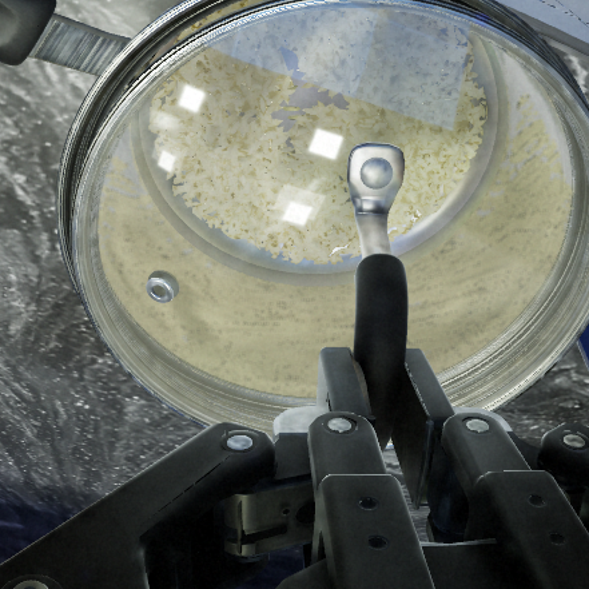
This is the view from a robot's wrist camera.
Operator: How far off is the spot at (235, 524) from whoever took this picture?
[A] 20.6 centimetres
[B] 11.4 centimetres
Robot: [B]
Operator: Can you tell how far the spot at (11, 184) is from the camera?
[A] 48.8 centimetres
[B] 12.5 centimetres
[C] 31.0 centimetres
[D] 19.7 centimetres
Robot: [C]
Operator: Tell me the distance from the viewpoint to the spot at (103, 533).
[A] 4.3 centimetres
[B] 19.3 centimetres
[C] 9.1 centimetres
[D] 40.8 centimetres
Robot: [C]
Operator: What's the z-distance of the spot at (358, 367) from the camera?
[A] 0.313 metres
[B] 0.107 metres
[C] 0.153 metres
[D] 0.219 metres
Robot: [C]
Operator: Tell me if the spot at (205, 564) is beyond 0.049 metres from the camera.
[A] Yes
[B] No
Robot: [A]
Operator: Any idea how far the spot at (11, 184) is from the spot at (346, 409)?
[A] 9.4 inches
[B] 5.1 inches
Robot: [A]
